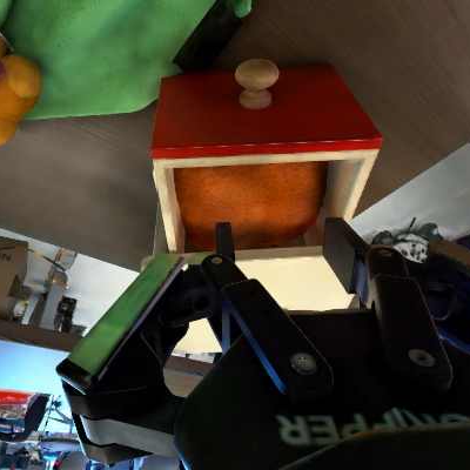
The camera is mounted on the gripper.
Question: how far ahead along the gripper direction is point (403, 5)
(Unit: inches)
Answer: Still 3.2 in.

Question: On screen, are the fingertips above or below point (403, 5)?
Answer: In the frame, the fingertips are below point (403, 5).

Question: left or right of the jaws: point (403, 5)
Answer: My answer: right.

